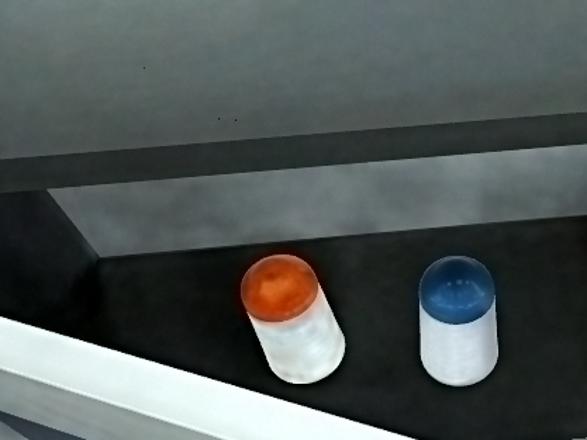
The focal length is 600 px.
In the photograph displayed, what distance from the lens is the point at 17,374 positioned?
4.39 inches

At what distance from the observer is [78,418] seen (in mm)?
122

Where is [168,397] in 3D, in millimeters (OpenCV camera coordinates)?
(-19, 29, 101)

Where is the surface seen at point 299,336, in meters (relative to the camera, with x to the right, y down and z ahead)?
(0.004, 0.047, 0.238)

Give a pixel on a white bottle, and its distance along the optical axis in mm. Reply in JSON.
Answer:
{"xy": [270, 294], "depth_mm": 228}

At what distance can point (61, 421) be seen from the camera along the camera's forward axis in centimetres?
13.0

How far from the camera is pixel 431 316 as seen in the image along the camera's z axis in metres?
0.216

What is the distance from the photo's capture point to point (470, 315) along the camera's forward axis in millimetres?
208

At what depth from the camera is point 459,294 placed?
20.7 cm

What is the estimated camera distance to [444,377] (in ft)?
0.784

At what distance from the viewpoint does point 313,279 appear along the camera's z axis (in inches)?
9.25
